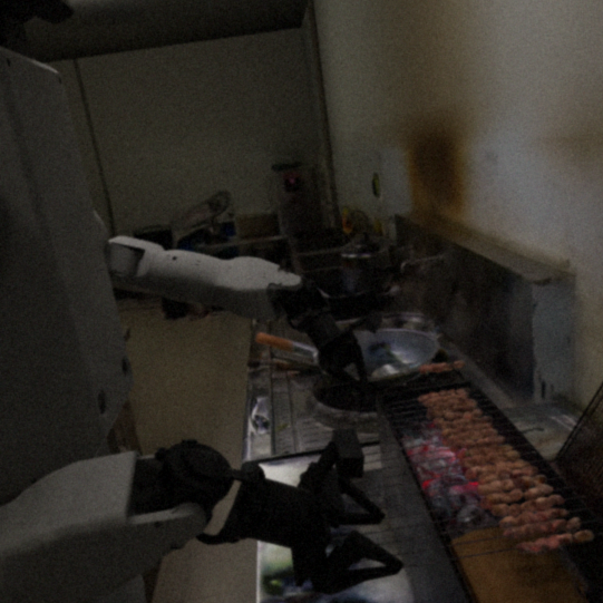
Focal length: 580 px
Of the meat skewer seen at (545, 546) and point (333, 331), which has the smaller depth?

the meat skewer seen at (545, 546)

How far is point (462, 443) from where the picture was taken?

around 86.5cm

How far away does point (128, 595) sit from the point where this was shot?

around 83.2cm

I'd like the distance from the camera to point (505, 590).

around 70.8cm

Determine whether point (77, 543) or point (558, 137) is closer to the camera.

point (77, 543)

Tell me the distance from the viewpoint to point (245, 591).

around 208.5cm

